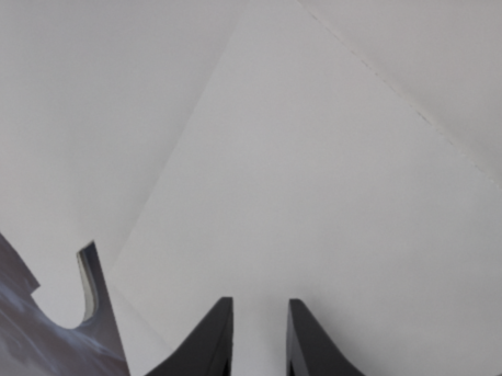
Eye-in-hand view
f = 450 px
Input: tell me up or down in the wrist image to point at the spot at pixel <117, 137>
Output: That's a move up.
Input: how to center the jaws on the spot at pixel <221, 128>? left or right, up or down, how much
Report lengths in millimetres.
Output: The offset is 10 mm to the left and 43 mm up.
Input: Is it a move to the right to line the TCP up with the spot at pixel <117, 137>? (yes/no)
Output: no
Input: How far do I need to slide sideways to line up with the spot at pixel <159, 53> (millimetres)?
Output: Something like 25 mm to the left.
Input: How far does the hand need to go straight ahead to be even with the spot at pixel <117, 137> (millimetres)?
Output: Around 40 mm forward.
Input: Would a 50 mm advance of the TCP along its approach vector fall short of the spot at pixel <159, 53>? (yes/no)
Output: no
Input: What's the approach distance from the fingertips to the spot at pixel <221, 128> (millimetres)?
Output: Roughly 18 mm.
